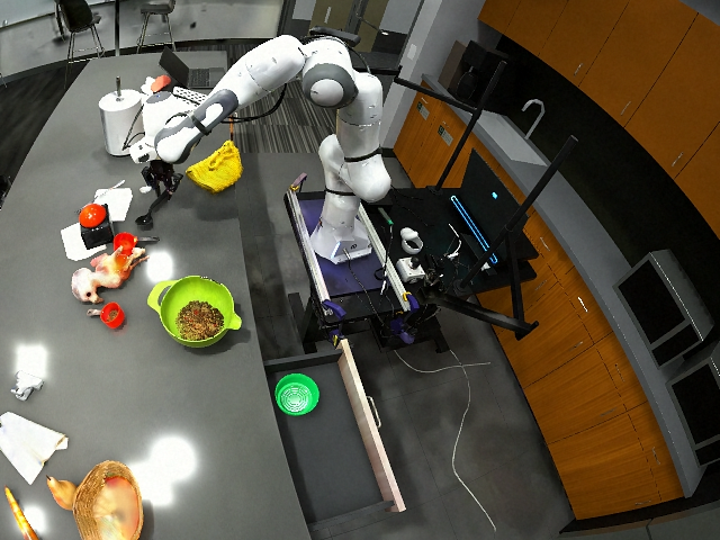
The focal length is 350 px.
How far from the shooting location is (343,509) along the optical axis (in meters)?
0.786

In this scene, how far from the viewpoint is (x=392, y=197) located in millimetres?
1543

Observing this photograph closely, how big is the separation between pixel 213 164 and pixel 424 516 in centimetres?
187.9

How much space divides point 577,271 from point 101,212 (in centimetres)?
205.9

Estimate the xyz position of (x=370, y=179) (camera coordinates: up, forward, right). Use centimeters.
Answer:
(23.6, 90.5, 2.8)

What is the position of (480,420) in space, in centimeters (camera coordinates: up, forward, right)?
(-89.5, 190.1, 72.1)

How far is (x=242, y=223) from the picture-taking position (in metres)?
2.290

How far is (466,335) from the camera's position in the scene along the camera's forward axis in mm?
2255

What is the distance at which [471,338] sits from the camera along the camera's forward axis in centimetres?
225.7

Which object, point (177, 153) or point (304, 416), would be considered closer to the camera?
point (177, 153)

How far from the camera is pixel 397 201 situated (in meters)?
1.523

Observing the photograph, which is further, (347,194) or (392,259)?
(392,259)

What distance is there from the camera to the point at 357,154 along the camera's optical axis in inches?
34.06

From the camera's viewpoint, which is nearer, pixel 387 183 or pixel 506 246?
pixel 387 183

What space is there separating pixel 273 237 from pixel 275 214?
224 millimetres

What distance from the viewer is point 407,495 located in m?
1.531

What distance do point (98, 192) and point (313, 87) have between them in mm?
907
